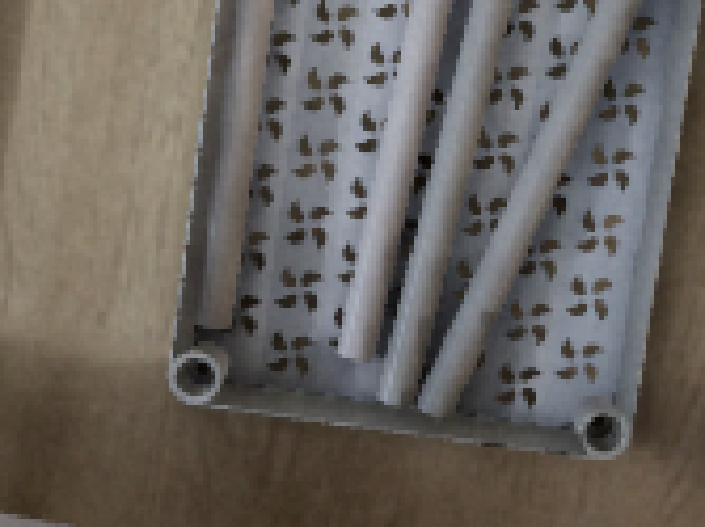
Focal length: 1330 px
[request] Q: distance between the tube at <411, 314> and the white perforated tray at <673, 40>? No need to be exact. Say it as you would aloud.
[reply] sixteen centimetres
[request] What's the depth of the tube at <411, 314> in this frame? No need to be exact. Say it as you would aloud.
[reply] fifty-seven centimetres
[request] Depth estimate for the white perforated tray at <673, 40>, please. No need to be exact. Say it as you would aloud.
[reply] fifty-seven centimetres
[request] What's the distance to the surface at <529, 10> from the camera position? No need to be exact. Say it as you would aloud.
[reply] fifty-eight centimetres
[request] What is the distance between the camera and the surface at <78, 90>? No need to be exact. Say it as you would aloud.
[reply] fifty-nine centimetres
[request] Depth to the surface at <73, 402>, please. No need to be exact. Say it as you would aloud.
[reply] sixty centimetres
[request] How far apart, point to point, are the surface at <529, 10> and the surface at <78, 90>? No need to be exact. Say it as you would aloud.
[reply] twenty centimetres
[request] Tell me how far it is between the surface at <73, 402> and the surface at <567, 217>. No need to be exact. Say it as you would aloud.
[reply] twenty-three centimetres
